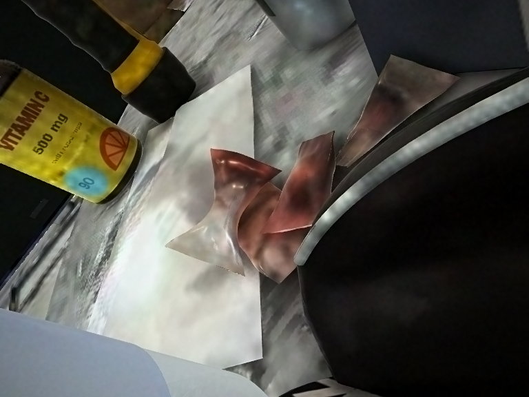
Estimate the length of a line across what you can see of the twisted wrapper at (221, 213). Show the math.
True size ≈ 5.6 cm
Edges: (204, 261), (243, 154)
Apparent size = √((243 - 204)² + (261 - 154)²) = 114 px
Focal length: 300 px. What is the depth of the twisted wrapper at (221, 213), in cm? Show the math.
Depth = focal length × true size / apparent size = 300 × 5.6 / 114 = 14.7 cm
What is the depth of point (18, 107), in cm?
22.8
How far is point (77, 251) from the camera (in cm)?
29.8
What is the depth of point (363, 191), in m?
0.054
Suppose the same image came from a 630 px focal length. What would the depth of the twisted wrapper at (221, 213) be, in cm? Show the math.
Depth = focal length × true size / apparent size = 630 × 5.6 / 114 = 30.9 cm
